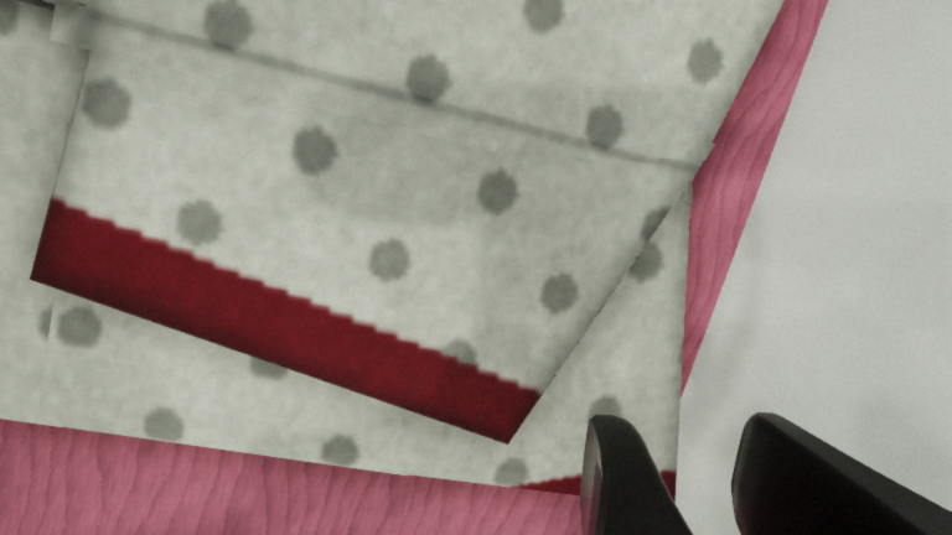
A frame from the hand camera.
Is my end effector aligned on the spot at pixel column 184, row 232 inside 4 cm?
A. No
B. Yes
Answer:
A.
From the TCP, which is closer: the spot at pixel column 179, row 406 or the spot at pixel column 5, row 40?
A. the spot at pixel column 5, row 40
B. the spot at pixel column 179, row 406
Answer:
B.
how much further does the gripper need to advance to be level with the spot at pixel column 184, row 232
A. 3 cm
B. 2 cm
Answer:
B.
